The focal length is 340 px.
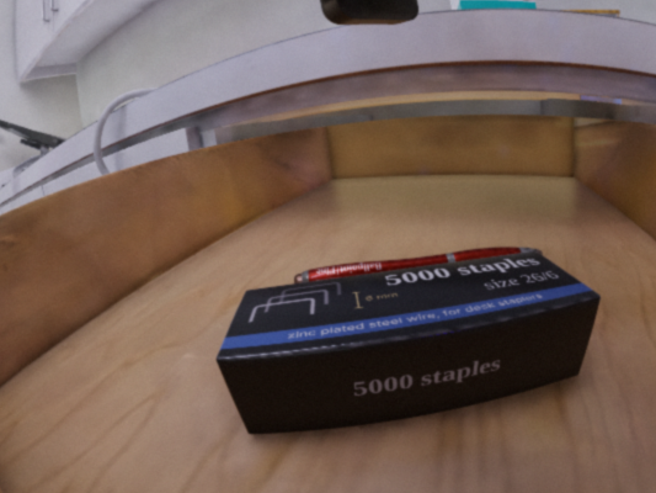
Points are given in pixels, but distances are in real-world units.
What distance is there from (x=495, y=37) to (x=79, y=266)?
0.304 m

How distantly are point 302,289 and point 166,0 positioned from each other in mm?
1304

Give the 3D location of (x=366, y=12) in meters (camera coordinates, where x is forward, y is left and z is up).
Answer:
(0.057, -0.007, 0.047)

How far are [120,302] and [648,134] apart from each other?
0.396 meters

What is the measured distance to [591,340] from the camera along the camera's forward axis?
10.0 cm

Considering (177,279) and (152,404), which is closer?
(152,404)

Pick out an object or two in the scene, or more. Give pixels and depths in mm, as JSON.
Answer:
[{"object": "cabinet door", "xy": [41, 24], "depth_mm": 745}, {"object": "black box", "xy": [472, 306], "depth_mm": 84}, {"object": "white power cord", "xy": [101, 118], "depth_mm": 316}]

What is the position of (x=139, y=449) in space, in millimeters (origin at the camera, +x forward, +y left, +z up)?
(86, 62, -64)

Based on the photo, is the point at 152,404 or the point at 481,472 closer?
the point at 481,472

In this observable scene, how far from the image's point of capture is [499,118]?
0.392 metres

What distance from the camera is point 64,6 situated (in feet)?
2.217

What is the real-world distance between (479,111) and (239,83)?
24.78 inches

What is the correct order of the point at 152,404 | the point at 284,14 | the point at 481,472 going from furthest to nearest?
1. the point at 284,14
2. the point at 152,404
3. the point at 481,472

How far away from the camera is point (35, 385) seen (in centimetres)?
11.8

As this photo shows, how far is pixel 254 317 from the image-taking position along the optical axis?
0.096 metres

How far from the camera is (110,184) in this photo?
0.193 m

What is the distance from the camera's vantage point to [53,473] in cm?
7.1

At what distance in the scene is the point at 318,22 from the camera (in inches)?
30.25
